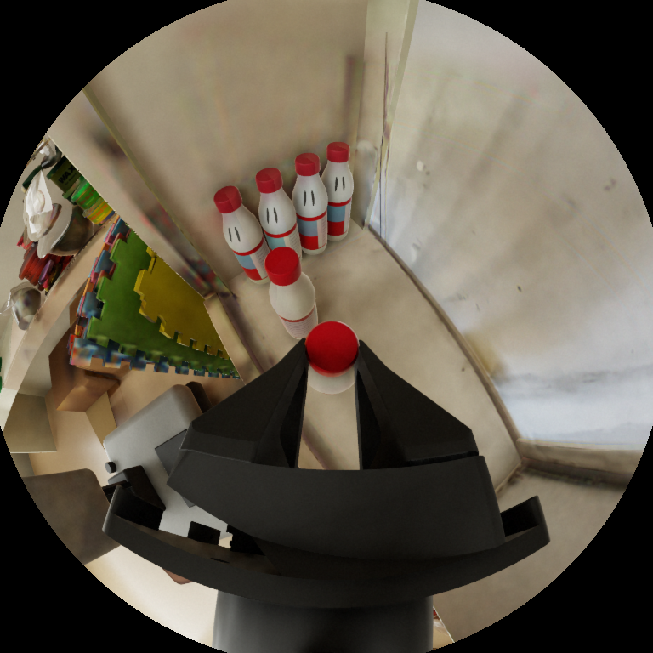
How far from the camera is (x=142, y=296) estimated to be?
0.221 metres

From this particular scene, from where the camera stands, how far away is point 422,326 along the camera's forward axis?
0.297 m

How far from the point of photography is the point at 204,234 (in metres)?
0.219

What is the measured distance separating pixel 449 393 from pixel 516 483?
18.7 centimetres

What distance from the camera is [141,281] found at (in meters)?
0.211

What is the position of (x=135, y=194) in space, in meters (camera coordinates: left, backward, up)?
(0.142, -0.114, 0.098)

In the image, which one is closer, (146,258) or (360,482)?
(360,482)

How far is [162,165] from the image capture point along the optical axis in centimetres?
12.5

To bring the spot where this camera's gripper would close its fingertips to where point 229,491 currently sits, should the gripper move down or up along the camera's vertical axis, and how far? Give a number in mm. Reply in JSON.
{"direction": "down", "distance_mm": 21}

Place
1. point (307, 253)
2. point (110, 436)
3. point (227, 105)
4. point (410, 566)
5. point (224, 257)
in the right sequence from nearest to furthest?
1. point (410, 566)
2. point (227, 105)
3. point (224, 257)
4. point (307, 253)
5. point (110, 436)

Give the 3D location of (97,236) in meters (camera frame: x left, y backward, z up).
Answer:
(0.486, -0.301, 0.190)

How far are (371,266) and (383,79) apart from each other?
0.796ft

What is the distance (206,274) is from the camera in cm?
24.2

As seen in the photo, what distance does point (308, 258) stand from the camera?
326mm

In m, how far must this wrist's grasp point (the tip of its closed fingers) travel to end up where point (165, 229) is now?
0.177

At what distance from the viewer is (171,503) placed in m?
0.442

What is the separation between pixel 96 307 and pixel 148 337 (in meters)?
0.105

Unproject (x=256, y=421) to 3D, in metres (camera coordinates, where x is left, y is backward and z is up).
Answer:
(0.016, -0.050, -0.022)

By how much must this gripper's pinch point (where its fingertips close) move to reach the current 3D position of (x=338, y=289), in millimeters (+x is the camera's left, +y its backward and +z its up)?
(-14, -192, 61)

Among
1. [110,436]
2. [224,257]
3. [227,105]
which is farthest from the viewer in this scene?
[110,436]

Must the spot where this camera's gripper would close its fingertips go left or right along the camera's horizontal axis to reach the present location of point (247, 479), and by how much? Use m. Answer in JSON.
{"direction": "left", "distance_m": 0.018}

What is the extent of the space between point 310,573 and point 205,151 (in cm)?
24.1

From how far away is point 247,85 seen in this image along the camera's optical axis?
4.13 inches

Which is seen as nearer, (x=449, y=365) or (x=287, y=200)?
(x=287, y=200)

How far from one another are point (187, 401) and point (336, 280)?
541mm

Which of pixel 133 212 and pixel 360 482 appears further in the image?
pixel 133 212

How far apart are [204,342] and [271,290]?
0.303m
